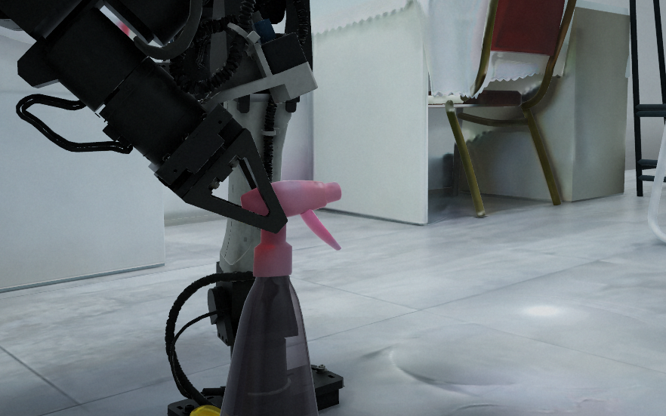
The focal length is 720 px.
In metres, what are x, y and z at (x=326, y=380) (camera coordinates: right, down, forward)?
(-0.008, 0.202, 0.842)

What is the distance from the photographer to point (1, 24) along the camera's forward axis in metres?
0.496

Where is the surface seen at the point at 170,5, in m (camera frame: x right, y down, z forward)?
(-0.113, -0.140, 0.495)

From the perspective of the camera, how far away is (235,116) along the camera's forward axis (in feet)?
2.370

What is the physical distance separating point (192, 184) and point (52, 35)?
142 millimetres

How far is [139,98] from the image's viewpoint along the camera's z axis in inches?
19.46

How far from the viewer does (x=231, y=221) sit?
780 millimetres

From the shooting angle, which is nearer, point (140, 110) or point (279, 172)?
point (140, 110)

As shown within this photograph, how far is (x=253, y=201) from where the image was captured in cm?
53.9

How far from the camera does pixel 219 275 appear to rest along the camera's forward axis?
74.6 centimetres

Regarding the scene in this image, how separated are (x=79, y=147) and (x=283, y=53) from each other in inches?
6.45

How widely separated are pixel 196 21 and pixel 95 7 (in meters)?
0.071

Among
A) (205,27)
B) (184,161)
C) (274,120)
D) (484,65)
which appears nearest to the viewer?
(184,161)

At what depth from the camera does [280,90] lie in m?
0.537

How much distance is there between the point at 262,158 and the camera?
74.2cm

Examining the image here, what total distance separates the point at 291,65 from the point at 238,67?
0.045 metres

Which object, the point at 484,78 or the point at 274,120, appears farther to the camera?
the point at 484,78
